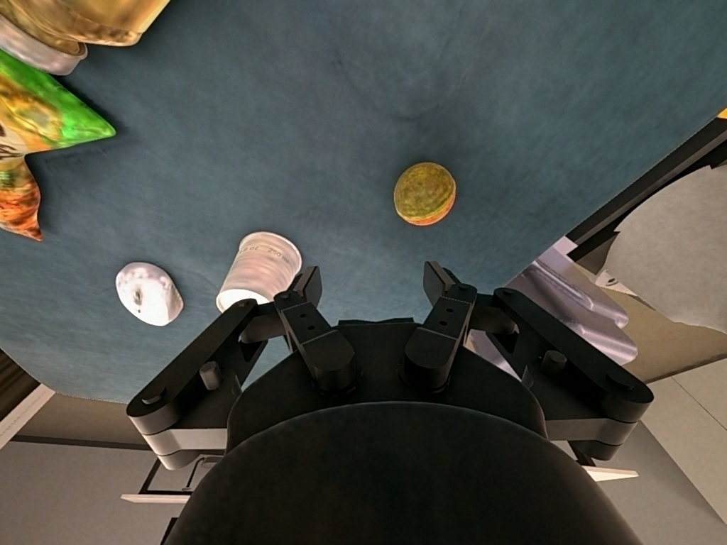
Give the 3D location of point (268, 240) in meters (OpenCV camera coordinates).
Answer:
(-0.105, -0.036, 0.246)

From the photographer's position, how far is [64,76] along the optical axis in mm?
165

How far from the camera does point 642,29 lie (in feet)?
0.497

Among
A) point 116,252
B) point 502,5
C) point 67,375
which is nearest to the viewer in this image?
point 502,5

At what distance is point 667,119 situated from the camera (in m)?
0.186

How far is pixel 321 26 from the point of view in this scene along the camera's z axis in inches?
5.88

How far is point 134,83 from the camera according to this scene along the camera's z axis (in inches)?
6.60

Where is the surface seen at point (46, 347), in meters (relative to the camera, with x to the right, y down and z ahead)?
(-0.587, 0.139, 0.411)

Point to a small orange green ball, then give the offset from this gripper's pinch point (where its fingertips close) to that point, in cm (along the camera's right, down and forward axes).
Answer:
(424,196), offset (4.3, -6.3, 1.9)

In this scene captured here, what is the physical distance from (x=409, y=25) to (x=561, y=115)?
0.464ft

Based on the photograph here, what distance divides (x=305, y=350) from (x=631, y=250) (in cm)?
35.2

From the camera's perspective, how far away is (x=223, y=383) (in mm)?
73

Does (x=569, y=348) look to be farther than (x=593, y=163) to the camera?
No

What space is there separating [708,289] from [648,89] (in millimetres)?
174

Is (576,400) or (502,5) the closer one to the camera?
(576,400)

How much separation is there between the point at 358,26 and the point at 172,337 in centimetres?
50.1

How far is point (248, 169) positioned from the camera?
20.9cm

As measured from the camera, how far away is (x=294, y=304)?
0.102 m

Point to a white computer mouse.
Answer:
(149, 296)
